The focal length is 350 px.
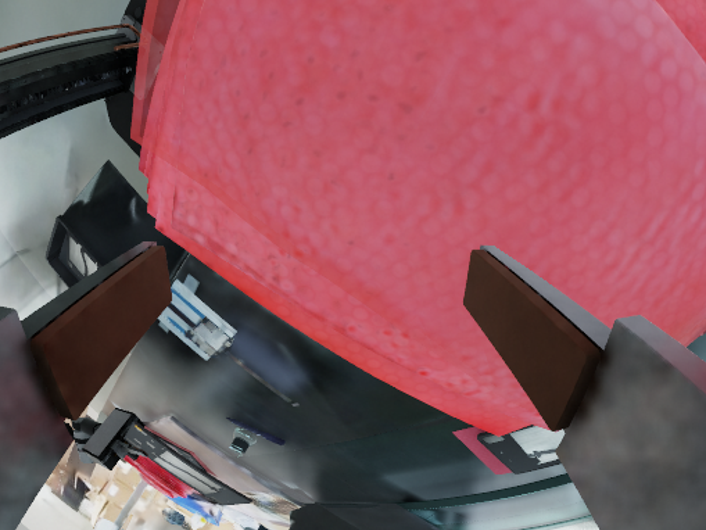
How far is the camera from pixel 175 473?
555 mm

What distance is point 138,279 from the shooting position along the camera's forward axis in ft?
0.209

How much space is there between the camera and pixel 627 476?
0.030 meters

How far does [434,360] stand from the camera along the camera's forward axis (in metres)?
0.183

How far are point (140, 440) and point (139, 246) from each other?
0.633m

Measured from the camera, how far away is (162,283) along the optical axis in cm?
7.6

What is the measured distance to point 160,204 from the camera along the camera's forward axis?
0.177 meters

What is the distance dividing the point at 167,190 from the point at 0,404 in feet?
0.543

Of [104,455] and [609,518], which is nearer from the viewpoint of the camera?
[609,518]

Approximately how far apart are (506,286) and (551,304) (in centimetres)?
1.2

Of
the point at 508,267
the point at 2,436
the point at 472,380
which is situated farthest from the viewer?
the point at 472,380

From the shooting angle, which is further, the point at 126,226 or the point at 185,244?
the point at 126,226

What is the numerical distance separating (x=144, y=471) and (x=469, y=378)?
149.5cm

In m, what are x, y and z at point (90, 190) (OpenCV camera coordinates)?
(-0.720, -0.195, 0.765)

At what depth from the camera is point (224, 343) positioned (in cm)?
48.4

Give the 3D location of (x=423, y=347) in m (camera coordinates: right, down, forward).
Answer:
(0.037, 0.043, 0.180)

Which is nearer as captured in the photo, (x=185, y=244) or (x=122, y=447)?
(x=185, y=244)

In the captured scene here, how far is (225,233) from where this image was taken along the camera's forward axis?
173mm

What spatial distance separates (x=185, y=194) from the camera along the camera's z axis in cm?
16.5

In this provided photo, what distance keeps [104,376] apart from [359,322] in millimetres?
140

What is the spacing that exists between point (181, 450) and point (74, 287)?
1.118 metres

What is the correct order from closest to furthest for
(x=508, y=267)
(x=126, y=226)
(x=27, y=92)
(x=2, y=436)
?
(x=2, y=436)
(x=508, y=267)
(x=27, y=92)
(x=126, y=226)

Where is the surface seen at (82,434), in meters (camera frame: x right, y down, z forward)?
(-0.654, 0.441, 0.621)
